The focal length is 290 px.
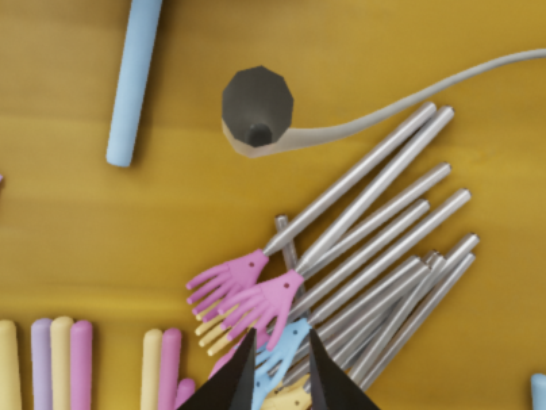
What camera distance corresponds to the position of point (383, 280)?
19.0cm

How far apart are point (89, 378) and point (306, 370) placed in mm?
168

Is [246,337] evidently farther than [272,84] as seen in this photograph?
Yes

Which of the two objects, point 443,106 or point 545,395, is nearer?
point 443,106

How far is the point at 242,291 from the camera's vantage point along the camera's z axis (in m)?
0.187

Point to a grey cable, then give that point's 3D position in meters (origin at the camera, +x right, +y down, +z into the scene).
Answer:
(249, 89), at (-0.001, -0.008, 0.020)

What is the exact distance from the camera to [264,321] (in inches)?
7.10

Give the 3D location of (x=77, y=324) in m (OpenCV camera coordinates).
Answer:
(-0.139, 0.088, 0.209)

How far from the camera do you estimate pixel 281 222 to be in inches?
7.42

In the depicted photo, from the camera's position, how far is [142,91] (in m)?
0.178

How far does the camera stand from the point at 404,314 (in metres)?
0.184

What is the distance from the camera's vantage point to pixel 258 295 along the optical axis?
0.601ft

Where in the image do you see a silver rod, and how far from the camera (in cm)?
[391, 233], 18.5 cm

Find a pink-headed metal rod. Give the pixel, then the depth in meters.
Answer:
[249,271], 0.186 meters

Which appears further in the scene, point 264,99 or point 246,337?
point 246,337

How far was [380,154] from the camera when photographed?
17.5 cm

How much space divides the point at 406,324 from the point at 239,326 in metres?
0.124

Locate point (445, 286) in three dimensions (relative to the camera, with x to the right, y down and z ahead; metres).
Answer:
(0.126, 0.059, 0.193)

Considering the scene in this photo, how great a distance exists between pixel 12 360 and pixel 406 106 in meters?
0.309

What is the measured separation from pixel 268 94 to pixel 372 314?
19.5 cm
